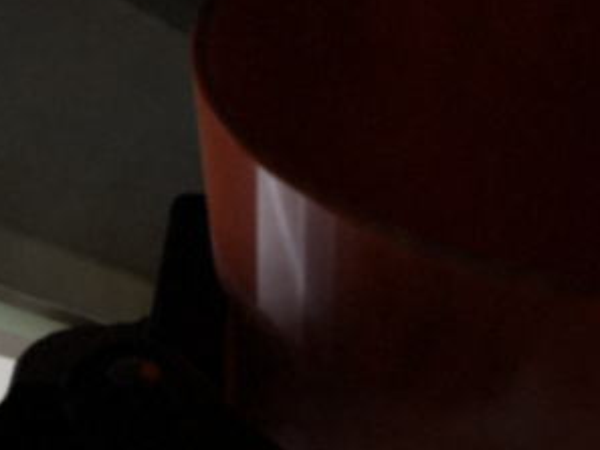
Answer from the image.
distance from the surface at 560,168 to the surface at 388,340? 2.8 inches.
How far back from the lens is the surface at 388,340? 4.5 inches.
Is the surface at 560,168 nearer to the point the photo was taken from than the surface at 409,408? No.
The surface at 338,444 closer than 3 inches to the lens? No.
Is the surface at 526,392 more remote from the camera than the surface at 514,200? No.
Can you tell how far the surface at 170,358 is from the camera? 4.7 inches.
How far would I have to move to get from the surface at 514,200 to the surface at 170,358 in a straight line? 2.9 inches.
Roughly how far is the surface at 338,444 from the surface at 409,408 in the actual scene? 0.4 inches.
